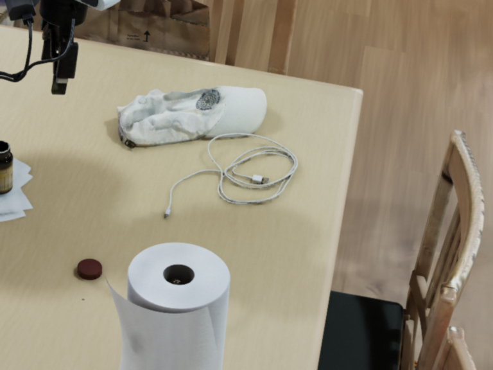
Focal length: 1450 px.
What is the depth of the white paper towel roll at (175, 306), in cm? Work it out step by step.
Real size ≈ 14.9 cm
Opposite edges: (115, 306), (227, 306)
Size in pixels = 227 - 115 = 112 px
Depth = focal length · real size / size in pixels = 1450 · 14.9 / 112 = 192.9 cm
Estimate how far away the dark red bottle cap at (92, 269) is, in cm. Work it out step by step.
Real size ≈ 4.0 cm
Opposite edges: (77, 269), (102, 269)
Size in pixels = 102 - 77 = 25 px
Depth = focal length · real size / size in pixels = 1450 · 4.0 / 25 = 232.0 cm
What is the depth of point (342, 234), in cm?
368.3
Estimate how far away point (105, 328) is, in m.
2.246
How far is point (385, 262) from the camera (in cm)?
361.5
